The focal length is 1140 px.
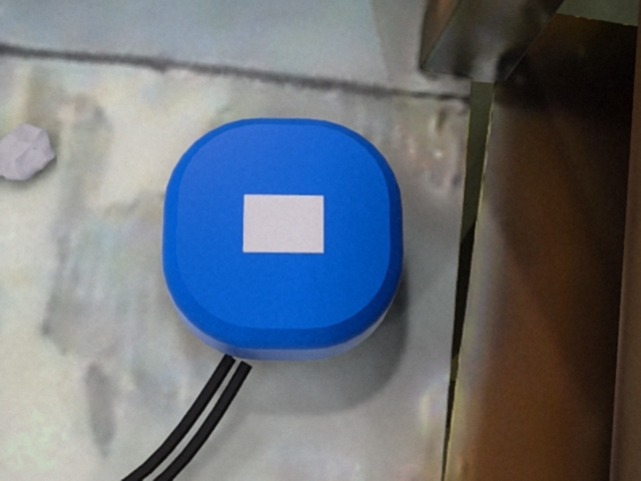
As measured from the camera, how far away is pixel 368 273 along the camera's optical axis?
338 mm

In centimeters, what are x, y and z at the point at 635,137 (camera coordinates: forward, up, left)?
(18.2, 1.6, -5.0)

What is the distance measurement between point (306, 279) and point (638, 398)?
0.590 feet

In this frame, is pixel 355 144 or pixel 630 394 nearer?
pixel 630 394

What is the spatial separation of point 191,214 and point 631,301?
18.9 centimetres

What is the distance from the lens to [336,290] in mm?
336

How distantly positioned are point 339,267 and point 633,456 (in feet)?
0.592

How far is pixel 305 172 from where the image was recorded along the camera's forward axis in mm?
346

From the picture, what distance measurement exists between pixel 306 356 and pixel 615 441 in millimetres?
184

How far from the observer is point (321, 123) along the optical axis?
352 mm

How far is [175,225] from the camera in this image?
1.114ft

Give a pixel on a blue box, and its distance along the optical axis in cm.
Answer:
(303, 214), 34.1 cm

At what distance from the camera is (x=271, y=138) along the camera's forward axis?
13.71 inches

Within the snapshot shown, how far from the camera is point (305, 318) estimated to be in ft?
1.093

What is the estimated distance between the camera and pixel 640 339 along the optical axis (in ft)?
0.548

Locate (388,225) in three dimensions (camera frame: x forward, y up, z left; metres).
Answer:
(0.342, 0.004, -0.020)

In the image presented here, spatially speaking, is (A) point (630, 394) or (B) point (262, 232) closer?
(A) point (630, 394)

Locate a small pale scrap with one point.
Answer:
(22, 143)
